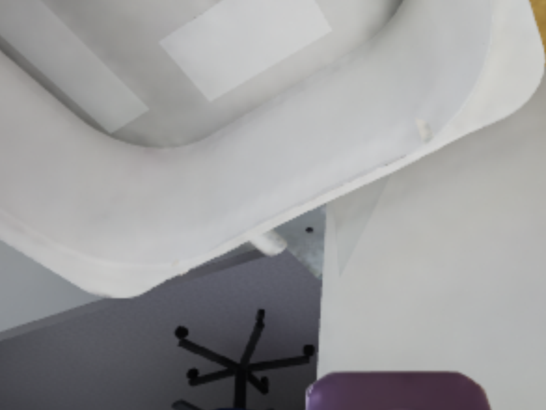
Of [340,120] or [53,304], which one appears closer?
[340,120]

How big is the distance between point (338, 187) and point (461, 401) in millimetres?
195

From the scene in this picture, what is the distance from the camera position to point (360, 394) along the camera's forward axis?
0.10 m

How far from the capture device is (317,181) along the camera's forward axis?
293mm

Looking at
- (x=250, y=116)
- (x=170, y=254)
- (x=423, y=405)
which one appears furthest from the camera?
(x=250, y=116)

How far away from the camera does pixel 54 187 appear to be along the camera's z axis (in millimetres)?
329

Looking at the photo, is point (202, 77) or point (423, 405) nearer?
point (423, 405)

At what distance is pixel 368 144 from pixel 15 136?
8.00 inches

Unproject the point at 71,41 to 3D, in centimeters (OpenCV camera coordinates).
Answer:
(-11.8, -9.7, 33.1)

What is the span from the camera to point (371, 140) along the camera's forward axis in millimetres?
285

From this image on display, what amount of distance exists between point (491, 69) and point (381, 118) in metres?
0.07

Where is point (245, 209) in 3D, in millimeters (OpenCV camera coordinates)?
(-16, 3, 318)

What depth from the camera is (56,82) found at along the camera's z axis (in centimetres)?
35.0

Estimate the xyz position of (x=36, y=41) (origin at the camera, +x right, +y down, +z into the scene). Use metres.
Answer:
(-0.139, -0.096, 0.331)

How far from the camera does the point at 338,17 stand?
316 millimetres

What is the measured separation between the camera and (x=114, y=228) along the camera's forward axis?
0.34 m

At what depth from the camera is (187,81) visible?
13.67 inches

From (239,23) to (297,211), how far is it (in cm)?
12.0

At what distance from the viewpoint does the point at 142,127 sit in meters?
0.37

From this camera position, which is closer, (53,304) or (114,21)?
(114,21)

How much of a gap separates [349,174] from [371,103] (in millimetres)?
47

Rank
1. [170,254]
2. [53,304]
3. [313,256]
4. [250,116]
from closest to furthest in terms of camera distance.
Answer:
[170,254]
[250,116]
[313,256]
[53,304]

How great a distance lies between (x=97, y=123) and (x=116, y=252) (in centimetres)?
9.7
